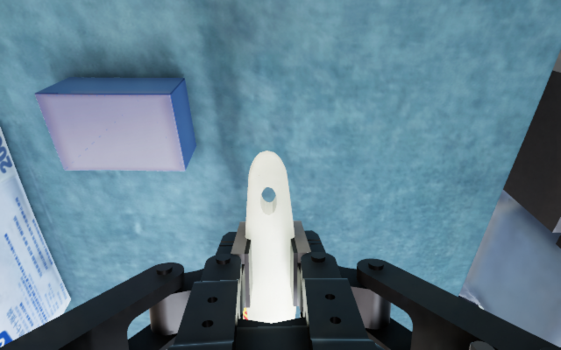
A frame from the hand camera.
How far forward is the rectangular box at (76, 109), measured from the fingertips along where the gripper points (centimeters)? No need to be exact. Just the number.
7

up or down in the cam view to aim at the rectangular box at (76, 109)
up

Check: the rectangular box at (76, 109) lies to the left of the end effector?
Yes.

